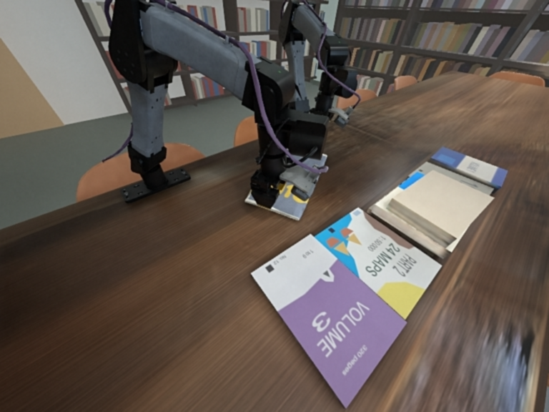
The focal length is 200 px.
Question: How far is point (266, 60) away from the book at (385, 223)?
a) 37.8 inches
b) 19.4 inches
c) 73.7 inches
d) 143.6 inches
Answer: b) 19.4 inches

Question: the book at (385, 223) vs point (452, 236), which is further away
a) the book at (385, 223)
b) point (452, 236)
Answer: a) the book at (385, 223)

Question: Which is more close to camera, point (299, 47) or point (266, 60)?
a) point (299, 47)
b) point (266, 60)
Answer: b) point (266, 60)

